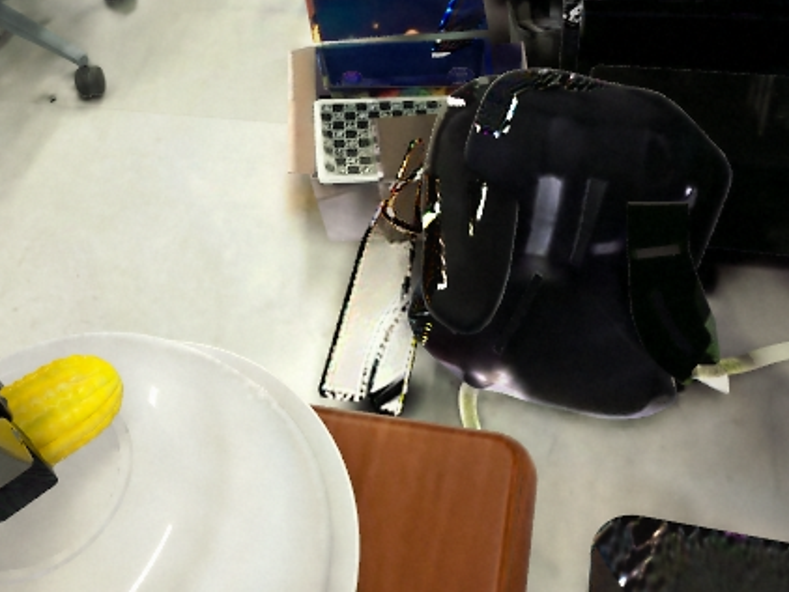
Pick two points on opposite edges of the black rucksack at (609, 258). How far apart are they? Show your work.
Real span: about 48.5 cm
Endpoints: (528, 69), (671, 404)
Span in the image = sqrt((671 - 528)^2 + (404 - 69)^2) = 364 px
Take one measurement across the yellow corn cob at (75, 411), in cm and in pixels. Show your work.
Real span: about 2.8 cm
Endpoints: (44, 364), (93, 438)
Span in the image = sqrt((93 - 44)^2 + (438 - 364)^2) = 89 px
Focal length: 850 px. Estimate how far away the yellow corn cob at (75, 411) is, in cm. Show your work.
Depth = focal length * real span / span in the image = 850 * 2.8 / 89 = 26.7 cm
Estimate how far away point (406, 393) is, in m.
1.26
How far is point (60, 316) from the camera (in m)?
1.46
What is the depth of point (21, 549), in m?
0.27
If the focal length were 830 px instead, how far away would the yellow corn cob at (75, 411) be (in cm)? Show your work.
Depth = focal length * real span / span in the image = 830 * 2.8 / 89 = 26.1 cm
